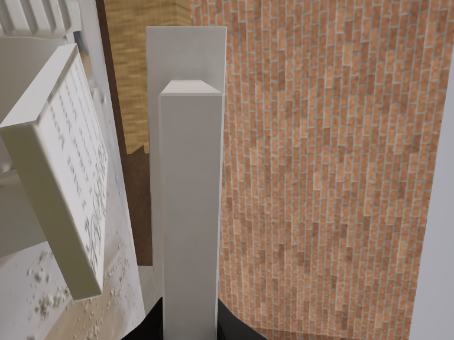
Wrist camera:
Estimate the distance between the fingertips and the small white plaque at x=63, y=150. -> ~10.6 cm
